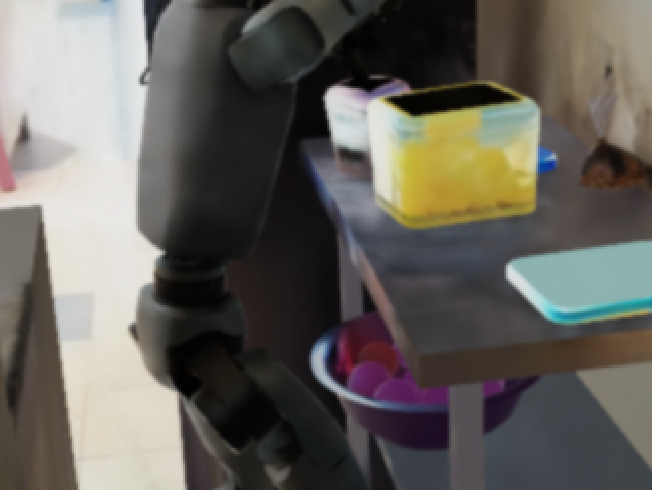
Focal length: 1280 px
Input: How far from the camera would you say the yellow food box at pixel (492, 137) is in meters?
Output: Approximately 1.58 m
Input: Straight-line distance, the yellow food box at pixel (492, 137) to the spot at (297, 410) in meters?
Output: Approximately 0.41 m
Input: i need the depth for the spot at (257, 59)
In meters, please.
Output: Approximately 1.35 m
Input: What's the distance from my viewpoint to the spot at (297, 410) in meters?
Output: Approximately 1.48 m
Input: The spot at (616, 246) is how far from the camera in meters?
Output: Approximately 1.47 m
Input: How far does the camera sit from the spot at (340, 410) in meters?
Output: Approximately 2.21 m
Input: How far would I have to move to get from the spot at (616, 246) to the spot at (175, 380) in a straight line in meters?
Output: Approximately 0.54 m
